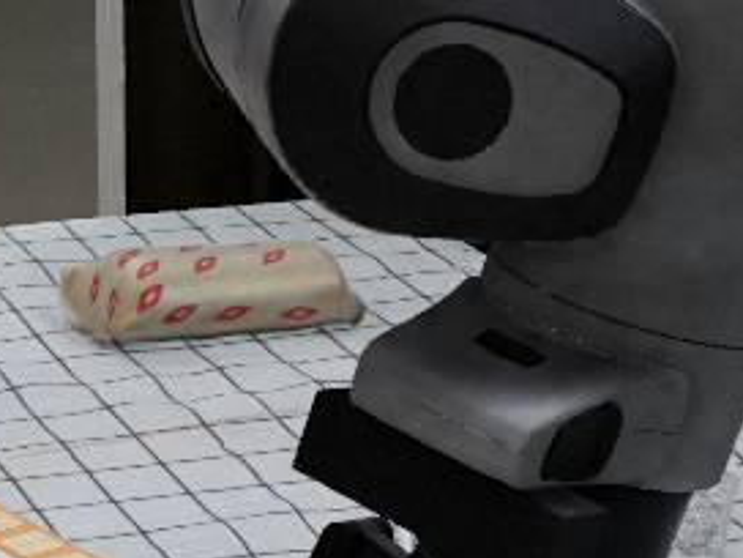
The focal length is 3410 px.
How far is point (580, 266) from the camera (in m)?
0.973
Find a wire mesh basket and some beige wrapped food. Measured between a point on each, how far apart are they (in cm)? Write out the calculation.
Wire mesh basket: pixel (719, 542), depth ≈ 149.7 cm
Beige wrapped food: pixel (285, 269), depth ≈ 186.5 cm
Gap across the image ≈ 22.2 cm
Depth gap = 186.5 − 149.7 = 36.8 cm
Straight-line distance = √(gap across the image² + depth gap²) = √(22.2² + 36.8²) = 43.0 cm
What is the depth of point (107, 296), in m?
1.871
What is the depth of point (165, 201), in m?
2.391
